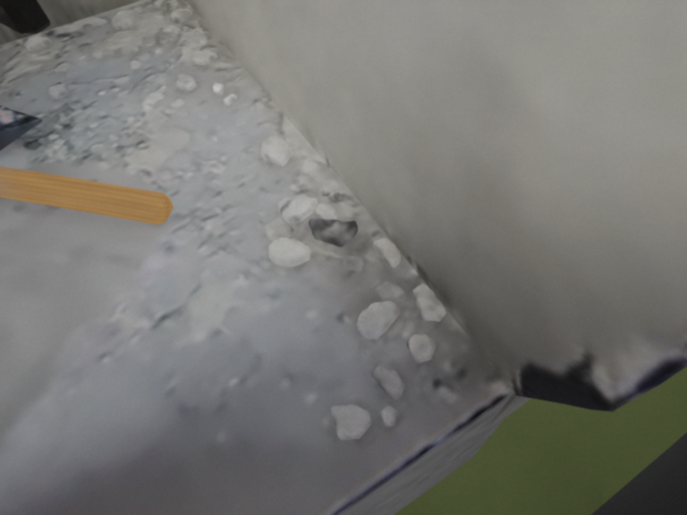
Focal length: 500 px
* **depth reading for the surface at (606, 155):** 22.3 centimeters
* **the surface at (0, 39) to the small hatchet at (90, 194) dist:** 34.8 centimeters
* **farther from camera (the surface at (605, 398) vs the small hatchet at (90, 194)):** the small hatchet at (90, 194)
